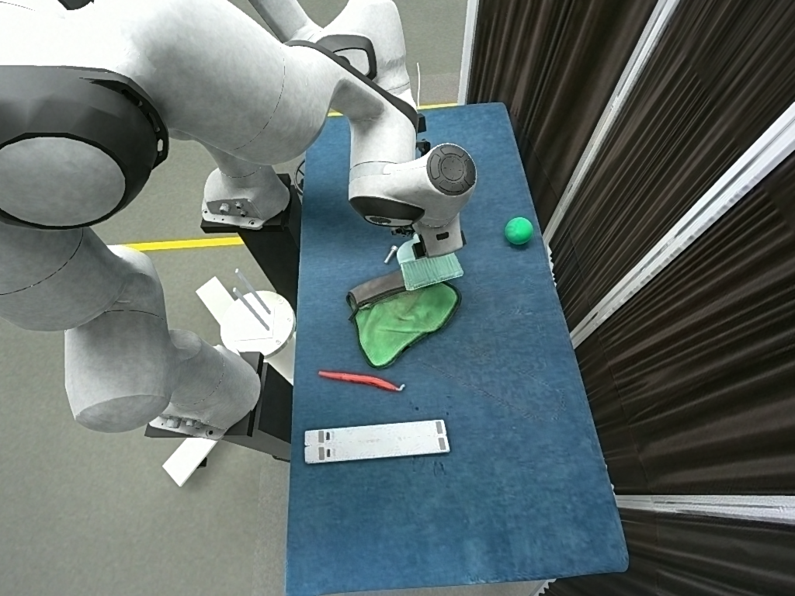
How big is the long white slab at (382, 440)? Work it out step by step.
Real size ≈ 27.3 cm
Edge pixels: (305, 447), (446, 435)
Size in the image = √((446 − 305)² + (447 − 435)²) = 142 px
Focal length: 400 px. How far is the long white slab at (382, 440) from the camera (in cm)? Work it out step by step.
Depth = focal length × real size ÷ size in the image = 400 × 27.3 ÷ 142 = 76.9 cm
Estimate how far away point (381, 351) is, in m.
0.861
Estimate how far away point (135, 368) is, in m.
0.464
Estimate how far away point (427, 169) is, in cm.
51.8
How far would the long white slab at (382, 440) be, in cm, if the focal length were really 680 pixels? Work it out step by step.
Depth = focal length × real size ÷ size in the image = 680 × 27.3 ÷ 142 = 130.7 cm
